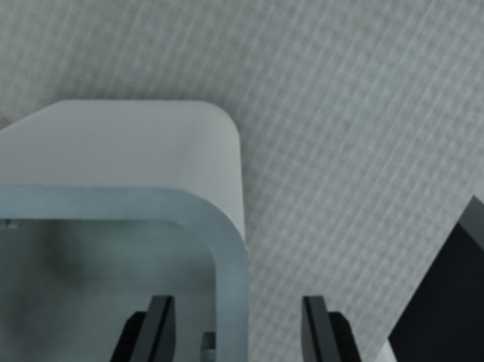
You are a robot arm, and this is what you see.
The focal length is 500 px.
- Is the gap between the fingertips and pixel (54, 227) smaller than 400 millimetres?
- Yes
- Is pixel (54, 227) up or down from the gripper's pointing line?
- Down
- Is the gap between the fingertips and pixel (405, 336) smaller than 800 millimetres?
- Yes
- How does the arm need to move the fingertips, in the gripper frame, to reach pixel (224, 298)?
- 5 millimetres to the left / 7 millimetres up / 6 millimetres forward
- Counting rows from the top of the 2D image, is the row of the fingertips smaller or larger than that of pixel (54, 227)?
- Larger
